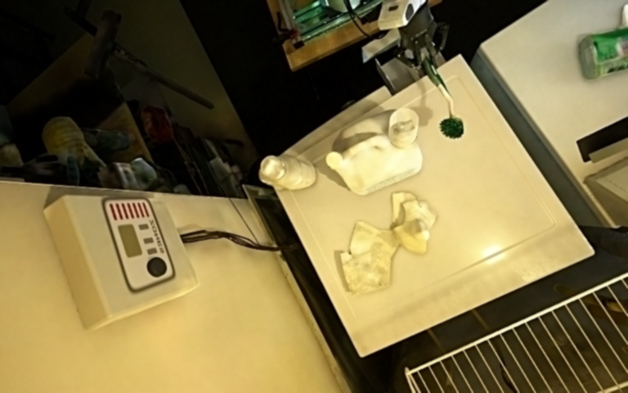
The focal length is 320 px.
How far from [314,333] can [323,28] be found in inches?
43.46

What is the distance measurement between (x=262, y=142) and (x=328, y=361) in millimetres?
1524

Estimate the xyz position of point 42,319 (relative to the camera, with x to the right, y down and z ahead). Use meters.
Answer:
(-0.335, 0.152, 0.400)

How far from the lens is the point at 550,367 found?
986 mm

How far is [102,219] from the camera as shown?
49.3 centimetres

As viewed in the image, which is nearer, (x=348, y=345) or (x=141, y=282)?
(x=141, y=282)

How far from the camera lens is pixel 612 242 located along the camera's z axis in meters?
1.075

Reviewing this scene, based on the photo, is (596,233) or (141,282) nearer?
(141,282)

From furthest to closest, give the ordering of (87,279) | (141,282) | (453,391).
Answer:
1. (453,391)
2. (141,282)
3. (87,279)

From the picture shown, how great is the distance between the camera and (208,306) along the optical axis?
0.673 metres

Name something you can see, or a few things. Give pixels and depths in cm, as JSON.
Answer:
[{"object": "white detergent bottle", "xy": [303, 173], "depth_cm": 93.0}, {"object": "crumpled cloth", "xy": [364, 246], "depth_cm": 96.7}, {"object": "large white detergent jug", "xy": [362, 146], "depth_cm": 73.4}, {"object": "green bottle", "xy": [598, 62], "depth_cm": 86.7}]

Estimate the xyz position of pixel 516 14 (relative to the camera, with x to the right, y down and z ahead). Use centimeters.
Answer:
(113.3, -101.9, 181.1)

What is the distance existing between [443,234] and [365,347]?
0.406 m

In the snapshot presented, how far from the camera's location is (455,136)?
2.550 feet

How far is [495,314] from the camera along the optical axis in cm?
152.0

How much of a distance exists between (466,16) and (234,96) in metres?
1.539

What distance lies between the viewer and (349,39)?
4.120 feet

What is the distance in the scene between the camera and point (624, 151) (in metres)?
0.887
